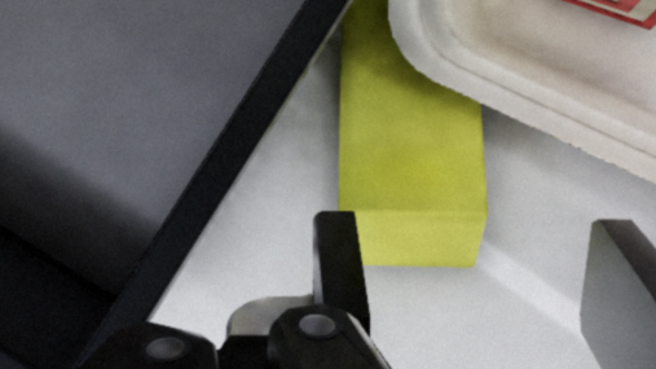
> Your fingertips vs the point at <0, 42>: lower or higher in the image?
lower
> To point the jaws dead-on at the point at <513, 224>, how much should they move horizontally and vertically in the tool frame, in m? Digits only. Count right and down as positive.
(0.019, 0.014)
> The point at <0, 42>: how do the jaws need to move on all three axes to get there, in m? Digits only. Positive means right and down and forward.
(-0.097, -0.022, 0.074)
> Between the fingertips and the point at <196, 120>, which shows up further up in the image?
the point at <196, 120>
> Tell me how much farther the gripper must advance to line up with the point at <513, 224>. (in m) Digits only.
0.050
